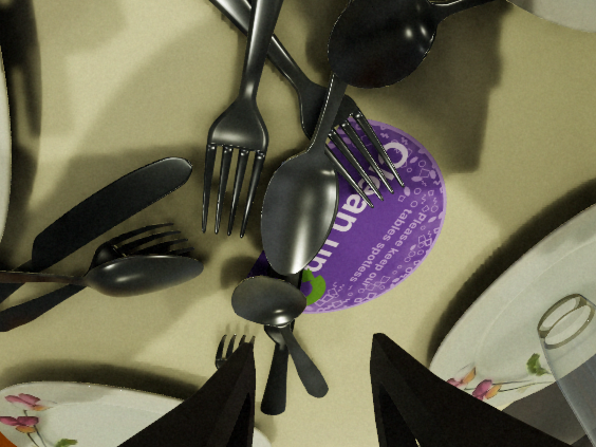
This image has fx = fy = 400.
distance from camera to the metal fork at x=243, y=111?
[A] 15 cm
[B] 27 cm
A
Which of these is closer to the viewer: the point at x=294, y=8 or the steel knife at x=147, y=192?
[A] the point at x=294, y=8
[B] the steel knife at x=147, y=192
A
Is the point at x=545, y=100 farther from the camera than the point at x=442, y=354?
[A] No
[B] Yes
A
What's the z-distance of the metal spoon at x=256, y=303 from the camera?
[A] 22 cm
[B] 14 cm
A
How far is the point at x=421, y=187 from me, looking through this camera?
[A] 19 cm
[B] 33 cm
A
